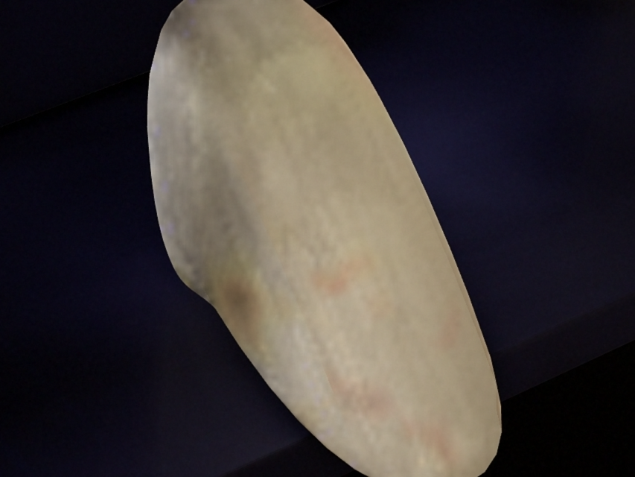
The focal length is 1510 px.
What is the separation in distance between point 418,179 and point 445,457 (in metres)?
0.06

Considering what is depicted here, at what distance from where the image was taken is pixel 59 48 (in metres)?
0.39

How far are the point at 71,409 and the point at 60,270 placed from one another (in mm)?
48

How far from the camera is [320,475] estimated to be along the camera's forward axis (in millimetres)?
301

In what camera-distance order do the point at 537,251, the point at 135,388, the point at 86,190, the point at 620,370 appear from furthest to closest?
1. the point at 620,370
2. the point at 86,190
3. the point at 537,251
4. the point at 135,388

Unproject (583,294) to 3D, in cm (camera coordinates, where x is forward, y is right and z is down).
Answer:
(32.7, 5.8, 1.2)

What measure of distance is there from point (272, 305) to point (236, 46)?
5.1 centimetres

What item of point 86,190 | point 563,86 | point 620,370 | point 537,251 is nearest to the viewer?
point 537,251

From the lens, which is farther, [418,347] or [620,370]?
[620,370]

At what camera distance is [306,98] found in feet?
0.96

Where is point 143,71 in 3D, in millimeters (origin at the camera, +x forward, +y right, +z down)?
(409, -47, -45)

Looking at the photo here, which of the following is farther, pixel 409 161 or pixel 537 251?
pixel 537 251

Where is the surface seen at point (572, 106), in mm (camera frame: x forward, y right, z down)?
(392, 66, -34)

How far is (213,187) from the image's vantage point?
29.2 centimetres

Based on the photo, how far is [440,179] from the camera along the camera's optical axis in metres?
0.37

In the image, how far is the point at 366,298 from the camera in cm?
28.5

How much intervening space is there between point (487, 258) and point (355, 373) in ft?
0.22

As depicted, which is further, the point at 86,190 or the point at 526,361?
the point at 86,190

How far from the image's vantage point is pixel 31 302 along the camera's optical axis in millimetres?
331

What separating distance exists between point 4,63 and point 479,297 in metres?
0.14

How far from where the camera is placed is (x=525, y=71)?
408 mm

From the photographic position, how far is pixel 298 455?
294 millimetres

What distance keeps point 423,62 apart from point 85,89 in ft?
0.30
